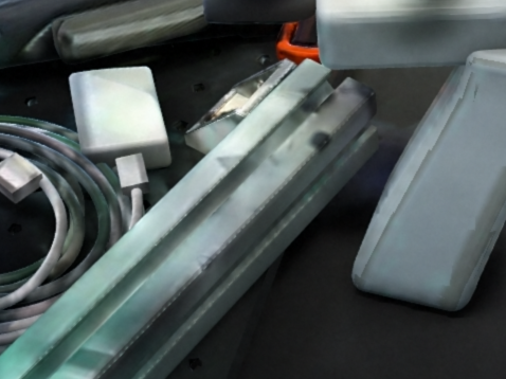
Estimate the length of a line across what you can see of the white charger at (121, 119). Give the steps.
Physical size ≈ 3.8 cm
Edge pixels: (77, 127), (160, 113)
Size in the image = √((160 - 77)² + (127 - 113)²) = 84 px
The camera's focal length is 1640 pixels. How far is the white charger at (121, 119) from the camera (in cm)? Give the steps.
Depth = focal length · physical size / size in the image = 1640 · 3.8 / 84 = 74.2 cm
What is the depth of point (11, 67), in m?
0.802
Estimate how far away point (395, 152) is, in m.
0.765
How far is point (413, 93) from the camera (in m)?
0.795
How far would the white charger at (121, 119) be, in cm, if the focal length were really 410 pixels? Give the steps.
Depth = focal length · physical size / size in the image = 410 · 3.8 / 84 = 18.5 cm
